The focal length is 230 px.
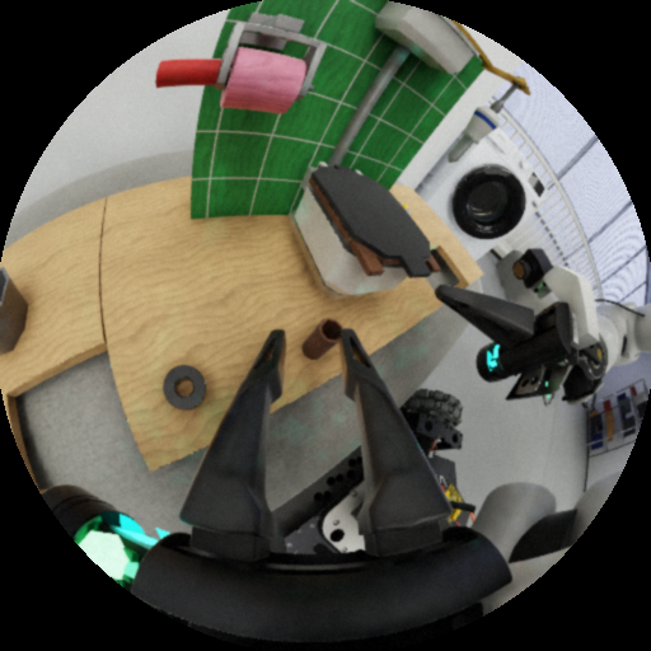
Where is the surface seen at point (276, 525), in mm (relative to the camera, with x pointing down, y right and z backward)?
(337, -82, -274)

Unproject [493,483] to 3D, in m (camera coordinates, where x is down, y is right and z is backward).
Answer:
(0.666, 0.708, -0.606)

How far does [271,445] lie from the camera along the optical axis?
0.474ft

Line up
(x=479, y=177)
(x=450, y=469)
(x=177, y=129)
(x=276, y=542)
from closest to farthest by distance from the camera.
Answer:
1. (x=276, y=542)
2. (x=177, y=129)
3. (x=450, y=469)
4. (x=479, y=177)

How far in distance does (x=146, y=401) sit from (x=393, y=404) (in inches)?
4.79

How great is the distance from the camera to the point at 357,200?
12.9cm

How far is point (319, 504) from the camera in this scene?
0.320 meters

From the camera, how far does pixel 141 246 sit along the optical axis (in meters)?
0.126

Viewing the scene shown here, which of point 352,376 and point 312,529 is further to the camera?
point 312,529

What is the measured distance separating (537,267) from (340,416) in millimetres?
224

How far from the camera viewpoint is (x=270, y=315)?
0.482ft

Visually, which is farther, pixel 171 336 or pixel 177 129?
pixel 177 129

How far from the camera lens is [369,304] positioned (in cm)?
18.9

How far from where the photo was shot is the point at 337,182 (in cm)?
13.1

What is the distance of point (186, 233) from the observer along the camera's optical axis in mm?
147

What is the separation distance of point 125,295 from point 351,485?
41.3cm

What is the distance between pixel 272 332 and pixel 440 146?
122.2cm

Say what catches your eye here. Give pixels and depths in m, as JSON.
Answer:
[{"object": "roll", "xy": [252, 92], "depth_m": 0.054}, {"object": "ring", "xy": [195, 399], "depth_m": 0.099}, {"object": "hollow brown cylinder", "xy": [322, 337], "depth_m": 0.121}, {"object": "washing machine door", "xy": [488, 206], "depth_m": 0.841}, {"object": "white tapered cylinder", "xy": [479, 125], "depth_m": 0.092}]
